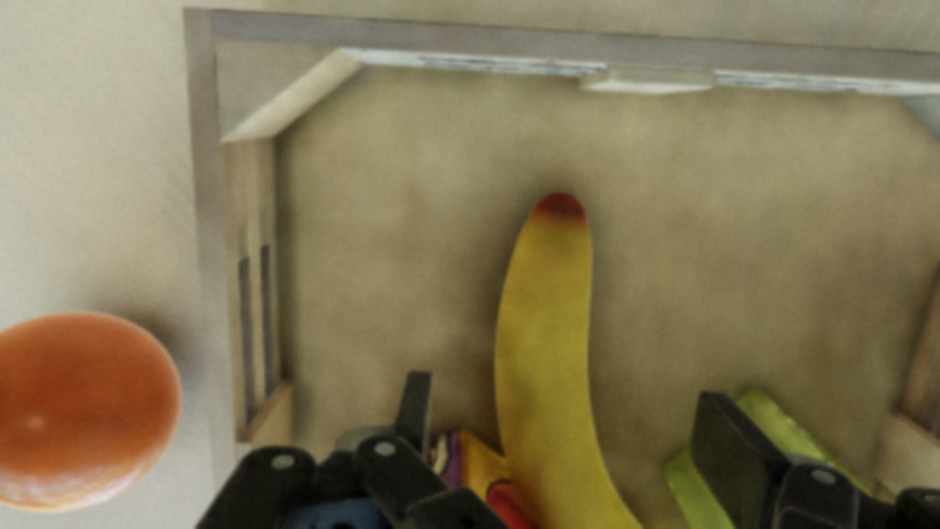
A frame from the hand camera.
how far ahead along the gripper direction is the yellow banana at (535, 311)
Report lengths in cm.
4
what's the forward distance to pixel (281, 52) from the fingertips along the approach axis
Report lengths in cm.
2
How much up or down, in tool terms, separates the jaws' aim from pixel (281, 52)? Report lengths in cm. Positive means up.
+10
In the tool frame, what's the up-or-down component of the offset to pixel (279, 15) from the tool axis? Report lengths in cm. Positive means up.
+11
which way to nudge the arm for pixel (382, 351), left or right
left
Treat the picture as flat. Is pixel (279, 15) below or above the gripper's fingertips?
above
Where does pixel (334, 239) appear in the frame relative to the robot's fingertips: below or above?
above
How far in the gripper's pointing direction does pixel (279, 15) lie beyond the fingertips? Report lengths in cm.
2
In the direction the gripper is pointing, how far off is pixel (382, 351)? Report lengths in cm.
7
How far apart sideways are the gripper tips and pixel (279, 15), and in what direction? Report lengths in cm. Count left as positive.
+8
